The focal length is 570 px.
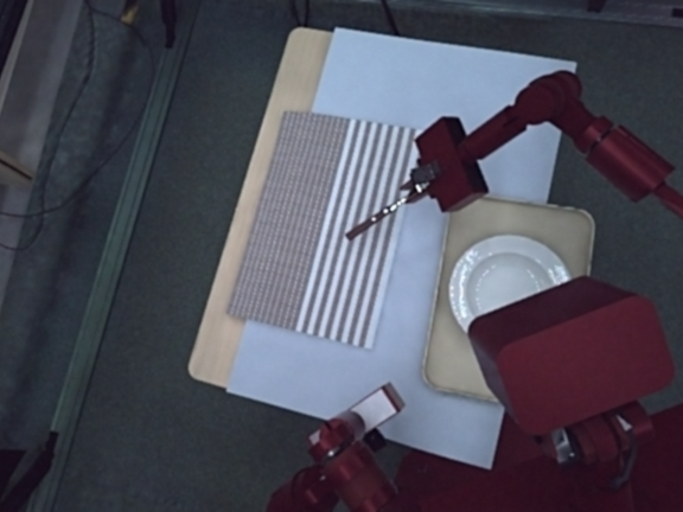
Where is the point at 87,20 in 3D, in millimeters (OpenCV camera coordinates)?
(-959, -888, 2094)

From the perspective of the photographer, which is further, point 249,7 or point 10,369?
point 249,7

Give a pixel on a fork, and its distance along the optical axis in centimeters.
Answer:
[357,232], 107.2 centimeters

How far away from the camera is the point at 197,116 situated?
6.434 feet

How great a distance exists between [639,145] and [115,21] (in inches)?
75.71

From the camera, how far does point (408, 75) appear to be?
1209 millimetres

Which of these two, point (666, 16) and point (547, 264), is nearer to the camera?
point (547, 264)

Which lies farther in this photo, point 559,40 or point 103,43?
point 103,43

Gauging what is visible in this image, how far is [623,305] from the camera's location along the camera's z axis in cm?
38.4

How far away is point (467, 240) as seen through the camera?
1.12m

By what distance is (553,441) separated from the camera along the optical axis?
0.41m

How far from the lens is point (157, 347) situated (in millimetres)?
1792

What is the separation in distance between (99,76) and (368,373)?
1600 millimetres

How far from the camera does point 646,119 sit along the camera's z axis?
1.82m

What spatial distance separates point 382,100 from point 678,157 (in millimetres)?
1086

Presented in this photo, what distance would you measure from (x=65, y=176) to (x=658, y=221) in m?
1.92

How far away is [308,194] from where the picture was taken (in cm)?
116.8

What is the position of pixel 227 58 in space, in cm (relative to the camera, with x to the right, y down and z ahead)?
(-40.6, -69.9, 200.1)
